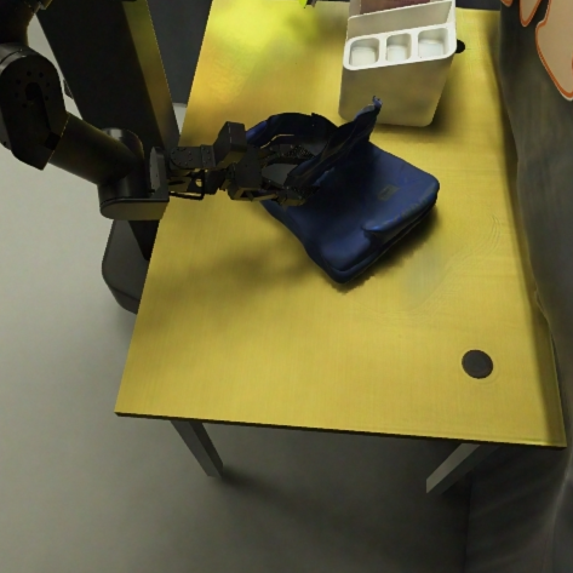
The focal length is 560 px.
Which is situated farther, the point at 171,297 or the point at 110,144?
the point at 171,297

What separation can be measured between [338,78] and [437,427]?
0.89 meters

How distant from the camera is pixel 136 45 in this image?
1.09 m

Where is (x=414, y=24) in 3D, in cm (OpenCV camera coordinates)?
(29.3, -59.2, 130.1)

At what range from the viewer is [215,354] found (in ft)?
3.36

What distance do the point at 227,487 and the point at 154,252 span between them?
0.81m

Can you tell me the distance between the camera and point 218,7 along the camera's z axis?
154.6cm

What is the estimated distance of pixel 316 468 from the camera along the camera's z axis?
1.63 meters

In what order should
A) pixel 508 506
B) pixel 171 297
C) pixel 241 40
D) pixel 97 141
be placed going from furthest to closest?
pixel 241 40
pixel 508 506
pixel 171 297
pixel 97 141

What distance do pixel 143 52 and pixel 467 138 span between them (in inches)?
28.36

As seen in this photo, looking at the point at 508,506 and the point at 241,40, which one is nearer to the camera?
the point at 508,506

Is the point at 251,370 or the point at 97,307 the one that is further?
the point at 97,307

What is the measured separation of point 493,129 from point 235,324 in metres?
0.76

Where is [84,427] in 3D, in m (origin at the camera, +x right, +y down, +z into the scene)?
(-0.623, 0.435, 1.714)

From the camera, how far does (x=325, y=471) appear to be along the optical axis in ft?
5.34

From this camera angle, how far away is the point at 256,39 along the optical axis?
1478mm

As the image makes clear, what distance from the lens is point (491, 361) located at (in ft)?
3.29

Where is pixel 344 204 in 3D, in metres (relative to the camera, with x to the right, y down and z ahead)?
(0.116, -0.162, 1.120)

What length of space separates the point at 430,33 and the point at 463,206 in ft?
1.23

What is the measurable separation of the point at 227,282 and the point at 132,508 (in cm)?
87.1

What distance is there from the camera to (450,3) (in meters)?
1.25

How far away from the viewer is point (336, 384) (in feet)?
3.25

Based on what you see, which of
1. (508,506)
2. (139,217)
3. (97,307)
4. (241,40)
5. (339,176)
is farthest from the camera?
(97,307)
